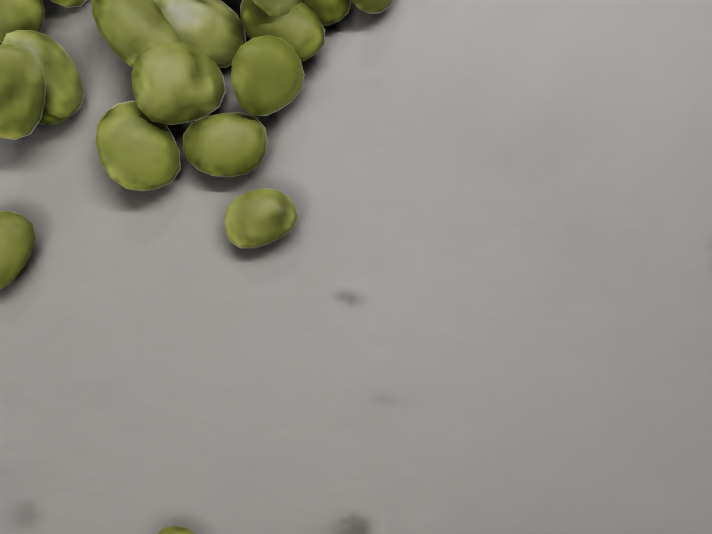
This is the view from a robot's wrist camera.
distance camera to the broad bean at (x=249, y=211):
19.1 cm
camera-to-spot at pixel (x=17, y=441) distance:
19.3 cm
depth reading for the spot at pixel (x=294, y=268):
19.8 cm
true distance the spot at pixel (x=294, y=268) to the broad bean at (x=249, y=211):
2.0 cm
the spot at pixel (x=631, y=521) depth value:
19.2 cm
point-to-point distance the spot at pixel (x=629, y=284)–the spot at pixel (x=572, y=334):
2.1 cm
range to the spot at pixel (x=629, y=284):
19.8 cm
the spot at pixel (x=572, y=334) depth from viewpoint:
19.6 cm
